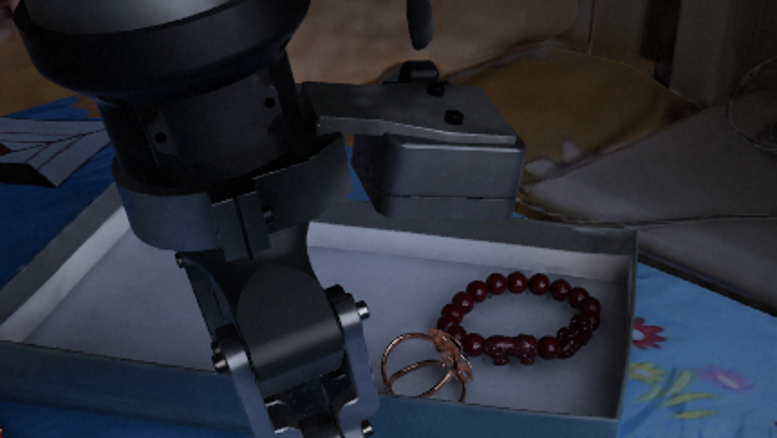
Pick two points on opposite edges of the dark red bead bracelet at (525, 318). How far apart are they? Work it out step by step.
Real size ~ 8.4 cm
Edges: (437, 318), (599, 318)
Apparent size = 599 - 437 = 162 px
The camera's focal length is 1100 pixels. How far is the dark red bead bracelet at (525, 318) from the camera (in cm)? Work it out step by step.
Depth = focal length * real size / apparent size = 1100 * 8.4 / 162 = 57.0 cm
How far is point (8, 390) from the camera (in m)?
0.506
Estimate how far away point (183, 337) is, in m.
0.559
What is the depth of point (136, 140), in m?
0.271
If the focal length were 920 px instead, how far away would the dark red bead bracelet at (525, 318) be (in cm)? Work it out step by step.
Depth = focal length * real size / apparent size = 920 * 8.4 / 162 = 47.7 cm
